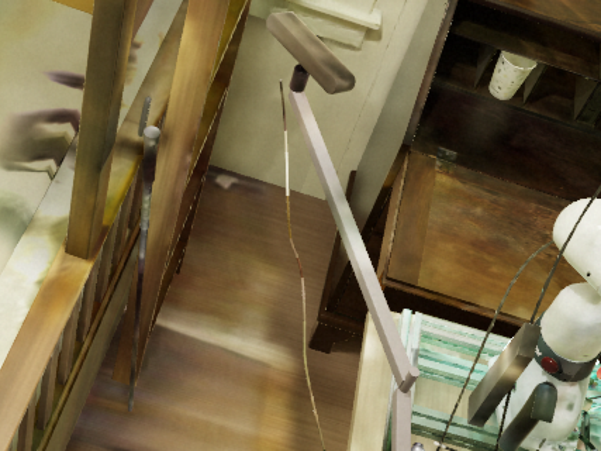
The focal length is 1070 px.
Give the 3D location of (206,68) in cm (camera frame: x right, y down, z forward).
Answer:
(-16.1, -26.8, 182.7)

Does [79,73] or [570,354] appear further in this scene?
[79,73]

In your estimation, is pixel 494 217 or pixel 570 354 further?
pixel 494 217

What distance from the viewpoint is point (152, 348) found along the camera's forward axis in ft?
9.00

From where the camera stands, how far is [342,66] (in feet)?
5.24

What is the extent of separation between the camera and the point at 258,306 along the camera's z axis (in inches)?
114.25

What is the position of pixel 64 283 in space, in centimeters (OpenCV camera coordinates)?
(-37.7, 9.3, 170.9)

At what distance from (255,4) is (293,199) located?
683 mm

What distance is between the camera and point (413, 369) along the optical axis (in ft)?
4.49

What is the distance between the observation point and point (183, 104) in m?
1.90

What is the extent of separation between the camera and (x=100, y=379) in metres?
2.65

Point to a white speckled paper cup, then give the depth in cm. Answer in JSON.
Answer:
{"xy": [504, 71], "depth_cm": 234.5}

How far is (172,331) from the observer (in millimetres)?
2788

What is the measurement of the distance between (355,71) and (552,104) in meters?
0.58

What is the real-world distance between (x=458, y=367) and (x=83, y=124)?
0.82 meters

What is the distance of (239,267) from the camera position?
2968mm

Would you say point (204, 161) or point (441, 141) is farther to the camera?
point (204, 161)

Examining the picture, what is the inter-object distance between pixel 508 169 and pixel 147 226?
786mm
